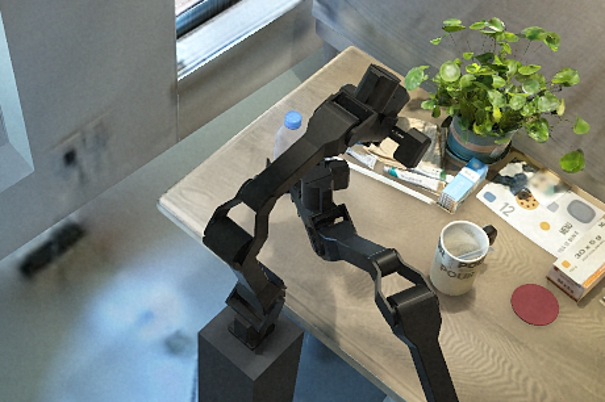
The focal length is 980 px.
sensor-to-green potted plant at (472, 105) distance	2.00 meters
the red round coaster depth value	1.85 meters
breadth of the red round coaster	0.09 meters
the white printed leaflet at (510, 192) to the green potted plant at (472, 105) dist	0.20 meters
